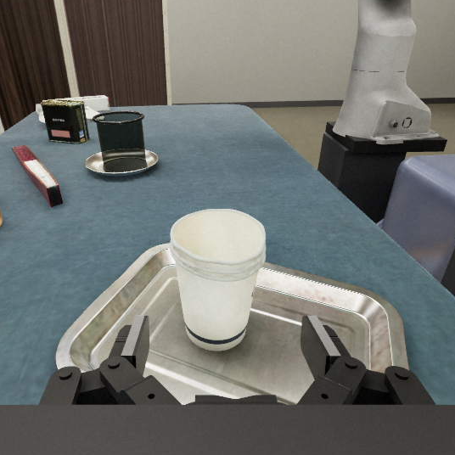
My fingers reach the paper cup at <215, 249> once I move 0.1 centimeters left, 0.6 centimeters up and 11.2 centimeters forward.
Pointing the fingers straight at the spot at pixel <228, 343> calls for a shift of 0.9 centimeters right and 6.1 centimeters down.
Measured sideways from the fingers, the position of the spot at pixel <90, 311> is 11.2 centimeters left.
Measured along the approach axis, the fingertips are short of the white paper cup at <224, 322> by 5.9 centimeters.
To be in line with the spot at pixel <176, 357>, the fingertips should slide 3.4 centimeters left.
For the fingertips to be even with the spot at pixel <228, 343>, the arm must advance 7.1 centimeters.
The gripper's remaining advance to be level with the spot at pixel <176, 357> is 6.7 centimeters.
